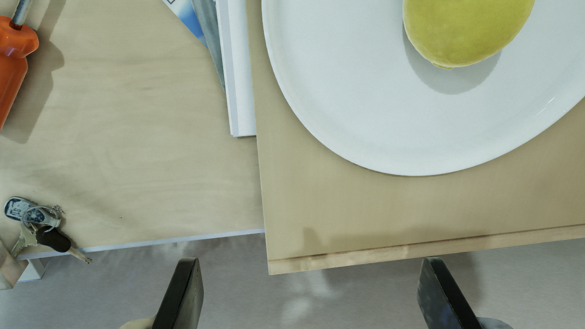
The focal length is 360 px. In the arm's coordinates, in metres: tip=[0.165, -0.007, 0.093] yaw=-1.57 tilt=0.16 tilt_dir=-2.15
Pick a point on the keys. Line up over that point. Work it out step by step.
Keys: at (30, 217)
Spot straight below the gripper: (276, 119)
Error right in the picture ≈ -0.224 m
Error up in the picture ≈ -0.097 m
Picture right, in the arm's axes = (cos(yaw), sin(yaw)) = (cos(-1.57), sin(-1.57)) = (0.001, -1.000)
Picture up, in the arm's axes = (-sin(yaw), cos(yaw)) = (1.000, 0.001)
Move = error right × picture right + error up × picture up = -0.224 × (0.001, -1.000) + (-0.097) × (1.000, 0.001) = (-0.097, 0.224) m
Goal = tip + move = (0.165, -0.007) + (-0.097, 0.224) = (0.068, 0.217) m
Length of the move = √((-0.097)² + 0.224²) = 0.244 m
Lined up already (within 0.02 m)? 0.244 ≥ 0.02, so no
